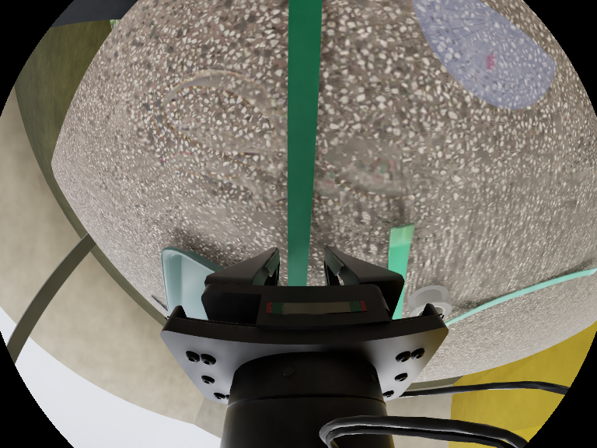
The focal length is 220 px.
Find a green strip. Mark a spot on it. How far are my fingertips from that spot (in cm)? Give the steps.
Where the fingertips would meet: at (302, 256), depth ≈ 16.1 cm
Green strip: at (306, 104), depth ≈ 10.0 cm
Ahead = object depth − fingertip depth = 10.0 − 16.1 = -6.1 cm
Right of the fingertips ≈ 0.1 cm
Down from the fingertips ≈ -8.5 cm
Straight-line distance = √(ahead² + right² + down²) = √((-6.1)² + 0.1² + (-8.5)²) = 10.5 cm
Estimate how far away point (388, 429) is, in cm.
1.9
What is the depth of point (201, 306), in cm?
29.3
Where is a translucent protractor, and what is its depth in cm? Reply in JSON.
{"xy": [450, 36], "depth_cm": 5.7}
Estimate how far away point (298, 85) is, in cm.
9.4
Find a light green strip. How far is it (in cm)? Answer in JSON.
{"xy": [403, 244], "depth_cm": 12.7}
